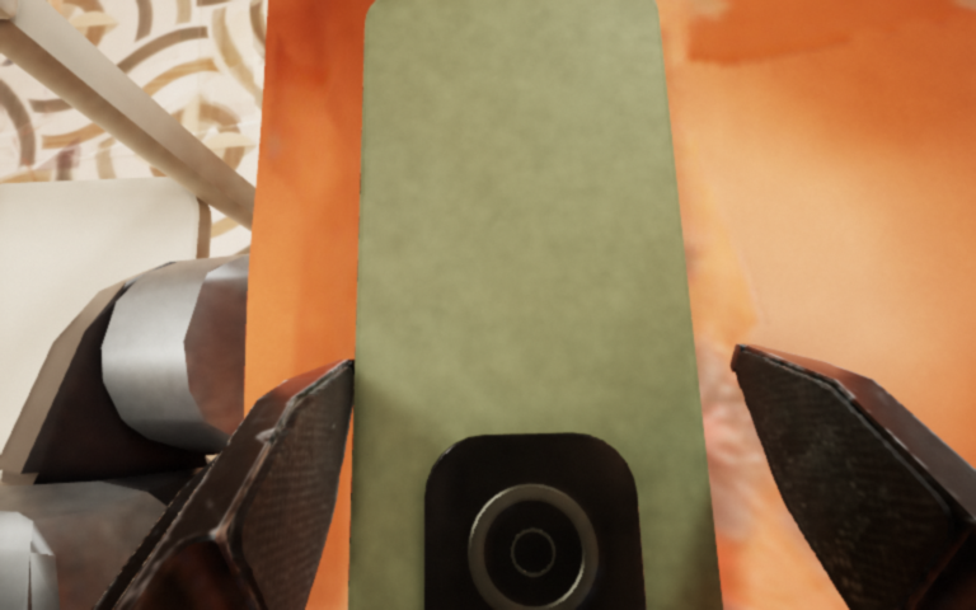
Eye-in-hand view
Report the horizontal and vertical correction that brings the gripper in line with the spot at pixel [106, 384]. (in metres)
0.161 metres to the left, 0.056 metres down

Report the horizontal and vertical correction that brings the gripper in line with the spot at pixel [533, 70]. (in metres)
0.001 metres to the left, 0.055 metres up

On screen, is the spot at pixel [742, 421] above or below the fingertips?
below

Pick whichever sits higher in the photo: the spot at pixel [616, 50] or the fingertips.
the spot at pixel [616, 50]

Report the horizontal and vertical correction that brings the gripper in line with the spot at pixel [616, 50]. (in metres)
0.019 metres to the right, 0.060 metres up

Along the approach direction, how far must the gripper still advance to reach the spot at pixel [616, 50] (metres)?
0.042 metres

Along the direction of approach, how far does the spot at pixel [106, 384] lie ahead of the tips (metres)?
0.059 metres

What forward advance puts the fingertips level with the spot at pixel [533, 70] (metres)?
0.039 metres

